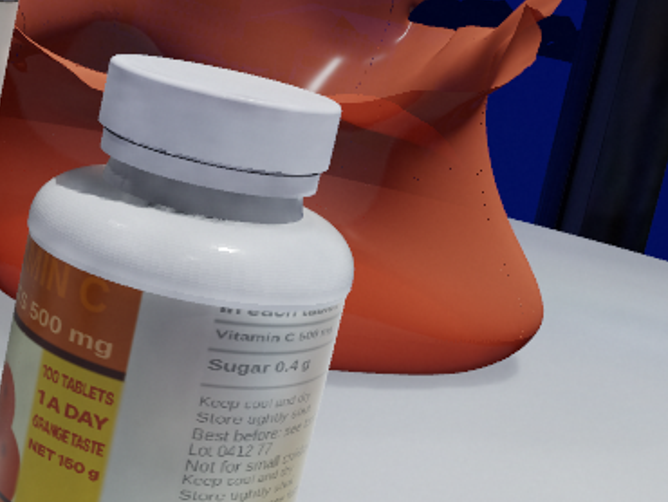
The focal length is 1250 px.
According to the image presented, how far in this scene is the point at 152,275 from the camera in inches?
7.28

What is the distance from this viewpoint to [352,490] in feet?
0.976

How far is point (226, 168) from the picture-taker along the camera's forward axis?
191 mm

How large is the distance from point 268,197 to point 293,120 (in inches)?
0.54

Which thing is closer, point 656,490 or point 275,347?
point 275,347

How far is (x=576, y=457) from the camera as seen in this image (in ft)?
1.173

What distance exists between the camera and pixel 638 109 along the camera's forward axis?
1.163m

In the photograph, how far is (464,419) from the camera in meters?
0.366

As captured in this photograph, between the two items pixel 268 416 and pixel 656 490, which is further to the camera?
pixel 656 490

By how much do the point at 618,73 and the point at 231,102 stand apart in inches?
40.56

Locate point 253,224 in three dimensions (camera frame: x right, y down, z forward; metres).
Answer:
(-0.013, -0.004, 0.196)

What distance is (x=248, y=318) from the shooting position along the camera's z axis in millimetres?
190

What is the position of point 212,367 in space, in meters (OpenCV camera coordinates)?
(-0.019, 0.018, 0.190)

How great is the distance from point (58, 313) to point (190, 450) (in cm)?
2.9

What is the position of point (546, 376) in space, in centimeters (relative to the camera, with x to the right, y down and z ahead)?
(7.2, 4.2, 43.1)

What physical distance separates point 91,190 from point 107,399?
33 millimetres

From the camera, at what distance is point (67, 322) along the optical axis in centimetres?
19.1

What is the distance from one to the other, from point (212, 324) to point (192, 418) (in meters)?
0.015

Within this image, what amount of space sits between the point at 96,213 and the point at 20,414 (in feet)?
0.118

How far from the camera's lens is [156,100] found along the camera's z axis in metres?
0.189
